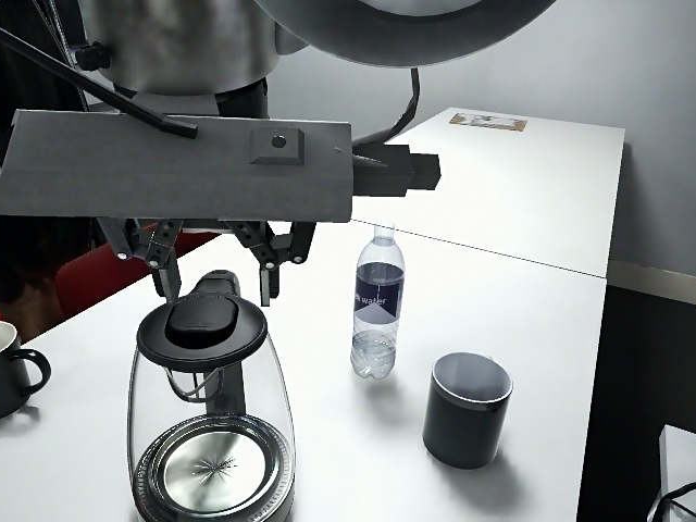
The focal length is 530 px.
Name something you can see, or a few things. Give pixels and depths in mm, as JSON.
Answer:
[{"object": "clear water bottle", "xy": [368, 310], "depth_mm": 670}, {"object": "kettle", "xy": [178, 465], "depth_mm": 426}]

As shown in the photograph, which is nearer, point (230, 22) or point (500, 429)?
point (230, 22)

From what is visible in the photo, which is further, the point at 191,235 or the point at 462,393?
the point at 191,235

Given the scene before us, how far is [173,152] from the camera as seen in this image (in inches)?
7.51

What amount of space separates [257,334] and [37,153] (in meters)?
0.276

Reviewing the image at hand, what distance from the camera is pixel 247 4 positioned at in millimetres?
210

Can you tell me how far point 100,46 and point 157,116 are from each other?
2.24 inches

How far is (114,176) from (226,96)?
76 millimetres

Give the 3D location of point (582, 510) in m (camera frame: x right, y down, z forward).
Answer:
(0.620, 0.662, 1.430)

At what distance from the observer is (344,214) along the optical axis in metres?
0.200

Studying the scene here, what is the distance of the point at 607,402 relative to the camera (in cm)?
182.0

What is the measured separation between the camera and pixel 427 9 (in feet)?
0.384

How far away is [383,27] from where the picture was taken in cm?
12.2

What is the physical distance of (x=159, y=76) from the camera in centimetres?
21.4

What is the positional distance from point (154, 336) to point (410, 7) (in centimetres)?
37.2

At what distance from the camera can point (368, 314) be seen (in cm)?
67.3

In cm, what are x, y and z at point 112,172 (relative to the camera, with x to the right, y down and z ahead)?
(-8.5, -3.2, 18.4)

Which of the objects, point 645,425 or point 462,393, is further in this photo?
point 645,425
